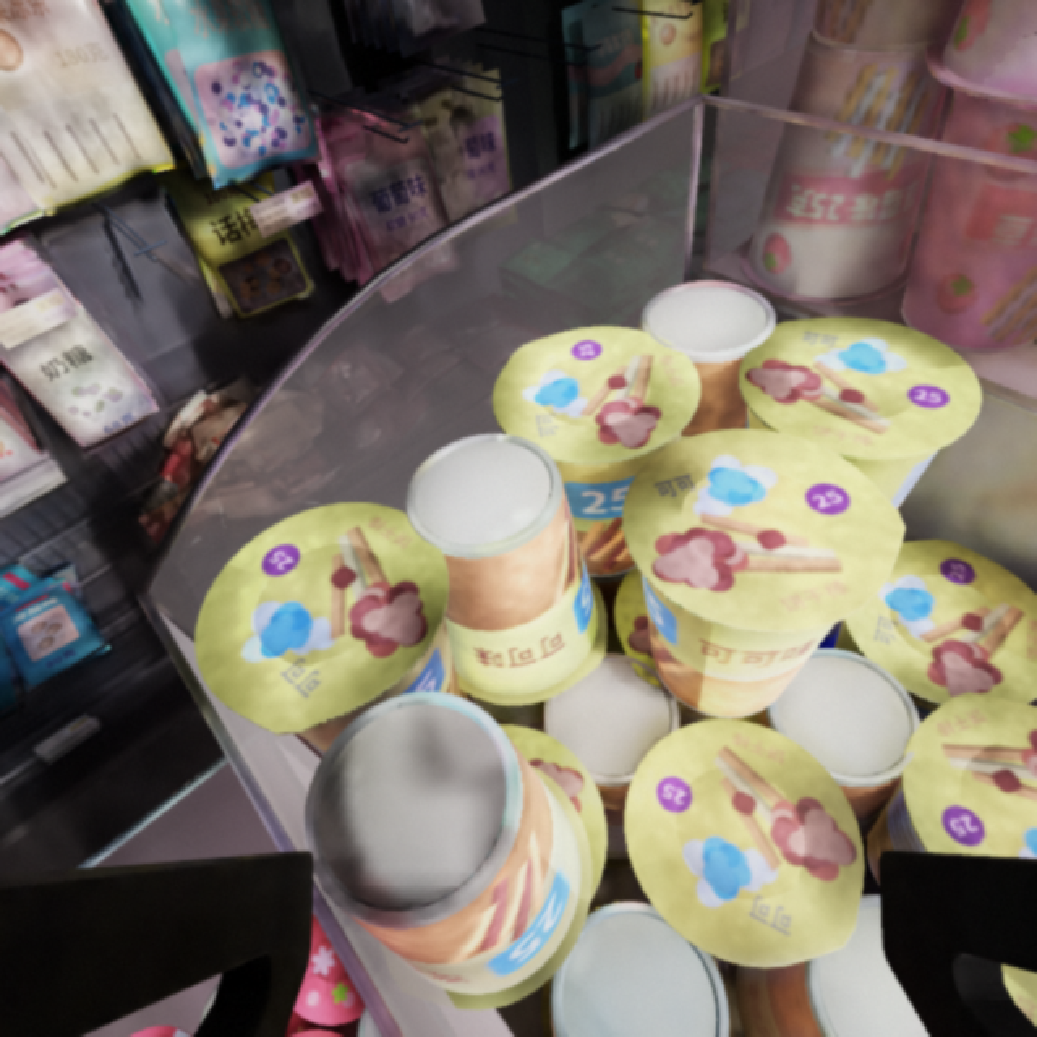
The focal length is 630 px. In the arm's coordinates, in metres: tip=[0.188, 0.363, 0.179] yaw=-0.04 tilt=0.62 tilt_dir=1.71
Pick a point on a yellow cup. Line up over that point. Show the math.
Yellow cup: at (341, 645)
Going straight down, the gripper lands at: (610, 972)
Error right in the image ≈ -0.063 m
Error up in the image ≈ 0.065 m
Image right, in the arm's axes = (cos(yaw), sin(yaw)) = (cos(-0.04), sin(-0.04)) = (0.999, -0.040)
Image up, in the arm's axes = (-sin(yaw), cos(yaw)) = (0.040, 0.999)
Move = error right × image right + error up × image up = -0.063 × (0.999, -0.040) + 0.065 × (0.040, 0.999) = (-0.060, 0.067) m
Goal = tip + move = (0.188, 0.363) + (-0.060, 0.067) = (0.128, 0.430) m
Length of the move = √((-0.060)² + 0.067²) = 0.090 m
Lined up before moving (within 0.02 m)? 0.090 ≥ 0.02, so no
